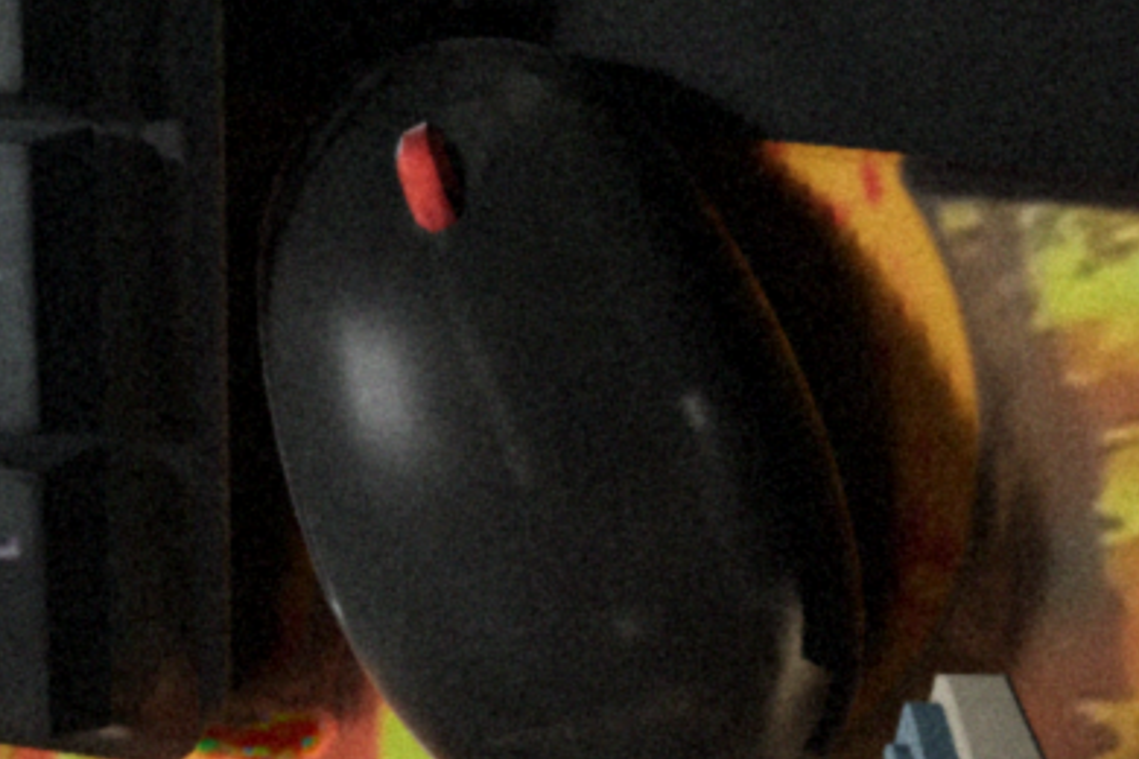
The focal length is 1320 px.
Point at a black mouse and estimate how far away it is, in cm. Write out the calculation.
Pixel: (661, 556)
Endpoints: (312, 558), (790, 349)
Size in pixels = √((790 - 312)² + (558 - 349)²) = 522 px
Real size ≈ 6.1 cm
Distance = focal length · real size / size in pixels = 1320 · 6.1 / 522 = 15.4 cm
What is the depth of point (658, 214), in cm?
15.2
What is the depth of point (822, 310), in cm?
17.0
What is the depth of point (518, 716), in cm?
14.7
